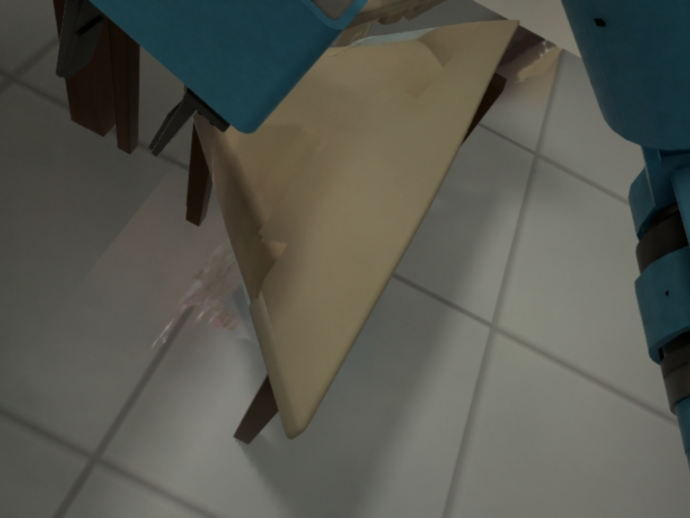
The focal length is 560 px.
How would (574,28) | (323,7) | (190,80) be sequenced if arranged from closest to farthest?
1. (574,28)
2. (323,7)
3. (190,80)

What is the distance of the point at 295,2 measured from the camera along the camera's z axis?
0.695 feet

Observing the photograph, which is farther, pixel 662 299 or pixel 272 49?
pixel 662 299

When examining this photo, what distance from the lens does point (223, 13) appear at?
22.8cm

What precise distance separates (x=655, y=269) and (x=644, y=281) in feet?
0.035

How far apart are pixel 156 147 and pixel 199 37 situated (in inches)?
4.21

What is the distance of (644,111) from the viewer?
205 millimetres

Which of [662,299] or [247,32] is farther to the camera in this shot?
[662,299]

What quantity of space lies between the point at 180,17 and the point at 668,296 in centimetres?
24.8

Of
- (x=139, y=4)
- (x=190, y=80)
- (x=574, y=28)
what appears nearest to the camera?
(x=574, y=28)

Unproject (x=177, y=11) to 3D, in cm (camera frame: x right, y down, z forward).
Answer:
(-7.2, -10.6, 23.7)

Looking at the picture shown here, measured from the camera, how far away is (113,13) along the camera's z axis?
0.253 metres

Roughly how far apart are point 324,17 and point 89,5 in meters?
0.145

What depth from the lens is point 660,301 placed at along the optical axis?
10.28 inches

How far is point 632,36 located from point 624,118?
0.048 m

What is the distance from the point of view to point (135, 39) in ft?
0.849

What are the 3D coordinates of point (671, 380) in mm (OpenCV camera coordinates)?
(145, 54, 256)

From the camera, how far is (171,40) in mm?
250

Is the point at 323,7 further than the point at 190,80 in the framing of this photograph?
No

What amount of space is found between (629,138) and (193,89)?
0.633 feet

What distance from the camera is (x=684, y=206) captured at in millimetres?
248

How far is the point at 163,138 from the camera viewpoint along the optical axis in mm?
323

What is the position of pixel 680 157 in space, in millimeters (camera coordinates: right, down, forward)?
(149, -45, 257)
